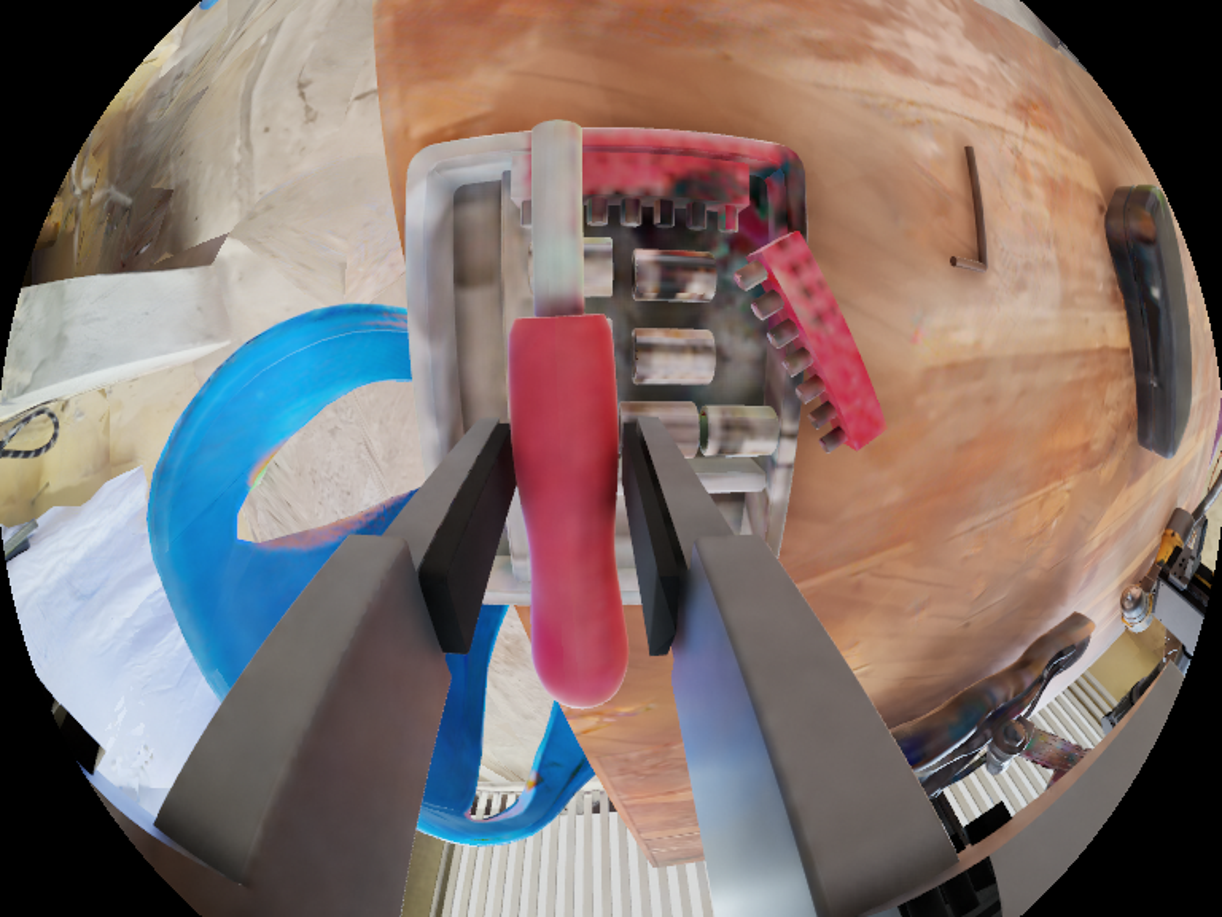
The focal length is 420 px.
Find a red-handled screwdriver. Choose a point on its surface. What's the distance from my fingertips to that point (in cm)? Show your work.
Where the fingertips would meet: pixel (568, 450), depth ~ 8.2 cm
Red-handled screwdriver: pixel (579, 607), depth ~ 7.2 cm
Ahead = object depth - fingertip depth = 7.2 - 8.2 = -1.0 cm
Right of the fingertips ~ 0.3 cm
Down from the fingertips ~ 2.8 cm
Straight-line distance = sqrt(ahead**2 + right**2 + down**2) = sqrt((-1.0)**2 + 0.3**2 + 2.8**2) = 3.0 cm
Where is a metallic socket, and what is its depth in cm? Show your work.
Position in the image: (748, 422)
Edges: (739, 406), (739, 454)
Span in pixels = 454 - 406 = 48 px
Actual span ~ 1.4 cm
Depth = focal length * actual span / span in pixels = 420 * 1.4 / 48 = 12.2 cm
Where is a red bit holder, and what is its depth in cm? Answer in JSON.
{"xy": [836, 365], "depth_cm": 10.3}
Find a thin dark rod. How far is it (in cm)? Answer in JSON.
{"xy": [969, 155], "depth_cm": 10.3}
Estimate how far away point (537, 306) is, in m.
0.060
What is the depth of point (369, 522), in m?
0.257
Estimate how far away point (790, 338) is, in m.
0.103
